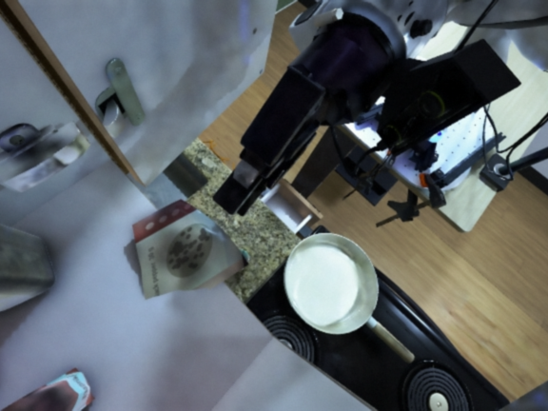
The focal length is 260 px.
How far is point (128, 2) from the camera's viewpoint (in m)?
0.150

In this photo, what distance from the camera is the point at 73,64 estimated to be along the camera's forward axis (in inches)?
5.58

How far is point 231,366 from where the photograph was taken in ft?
0.668

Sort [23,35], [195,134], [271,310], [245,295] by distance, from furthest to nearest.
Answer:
[245,295], [271,310], [195,134], [23,35]

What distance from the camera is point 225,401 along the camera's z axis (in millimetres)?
182

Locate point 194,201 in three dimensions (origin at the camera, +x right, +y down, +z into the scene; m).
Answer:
(-0.293, -0.015, 0.906)

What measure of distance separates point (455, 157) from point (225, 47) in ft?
2.754

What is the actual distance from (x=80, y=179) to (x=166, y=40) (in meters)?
0.147

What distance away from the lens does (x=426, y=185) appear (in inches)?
30.87

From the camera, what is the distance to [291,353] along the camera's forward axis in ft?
0.531

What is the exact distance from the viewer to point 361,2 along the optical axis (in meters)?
0.195

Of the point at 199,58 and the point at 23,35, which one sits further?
the point at 199,58

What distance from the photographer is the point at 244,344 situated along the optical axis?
0.211 metres

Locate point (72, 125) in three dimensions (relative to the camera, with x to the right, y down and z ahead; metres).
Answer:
(-0.142, -0.056, 0.167)

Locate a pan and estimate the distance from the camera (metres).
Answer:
(324, 283), 0.829 metres

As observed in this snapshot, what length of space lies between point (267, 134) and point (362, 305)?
2.596ft

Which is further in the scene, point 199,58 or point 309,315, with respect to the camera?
point 309,315

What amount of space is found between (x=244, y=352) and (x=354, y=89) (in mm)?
224
